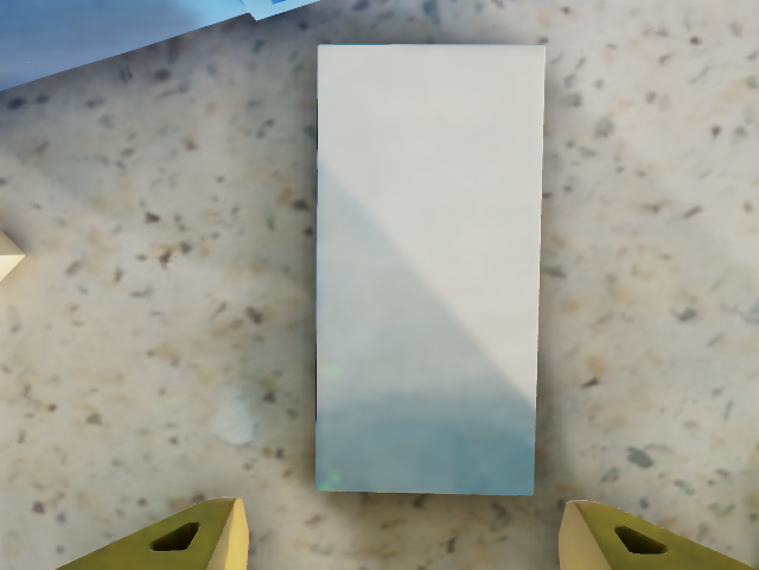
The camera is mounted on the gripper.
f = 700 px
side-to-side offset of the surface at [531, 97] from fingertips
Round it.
Right 2cm.
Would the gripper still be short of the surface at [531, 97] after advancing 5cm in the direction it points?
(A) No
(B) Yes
A
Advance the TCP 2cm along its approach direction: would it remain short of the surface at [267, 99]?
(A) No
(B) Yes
B
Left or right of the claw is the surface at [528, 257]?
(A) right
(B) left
A
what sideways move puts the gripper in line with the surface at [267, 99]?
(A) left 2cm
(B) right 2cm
A
